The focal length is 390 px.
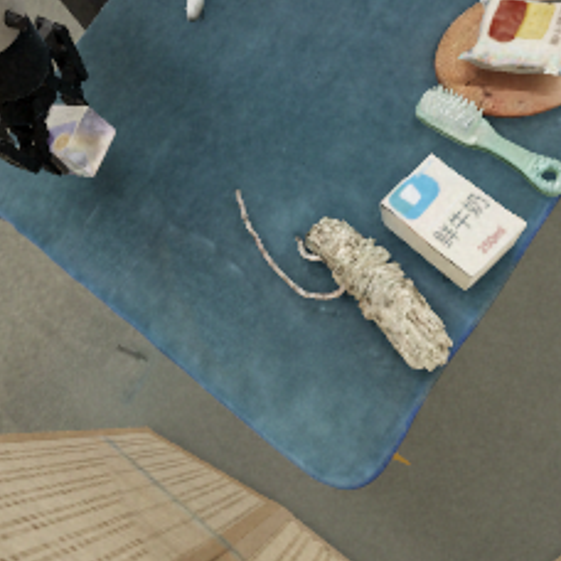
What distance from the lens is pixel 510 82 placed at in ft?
1.312

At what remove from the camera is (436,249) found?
0.332 meters

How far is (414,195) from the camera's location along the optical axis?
353 mm

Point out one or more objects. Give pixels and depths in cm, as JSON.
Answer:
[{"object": "green brush", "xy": [478, 139], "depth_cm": 39.0}]

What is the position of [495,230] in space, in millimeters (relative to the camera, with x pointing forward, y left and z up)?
(321, -185, 37)

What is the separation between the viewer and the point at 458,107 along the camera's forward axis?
1.283 feet

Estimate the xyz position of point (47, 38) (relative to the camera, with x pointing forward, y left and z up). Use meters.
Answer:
(0.398, 0.208, 0.215)

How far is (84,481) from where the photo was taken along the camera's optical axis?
720 millimetres

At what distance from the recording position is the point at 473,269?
31.5 cm

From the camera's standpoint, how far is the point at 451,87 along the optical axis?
1.380ft

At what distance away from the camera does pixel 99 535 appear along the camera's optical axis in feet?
1.880
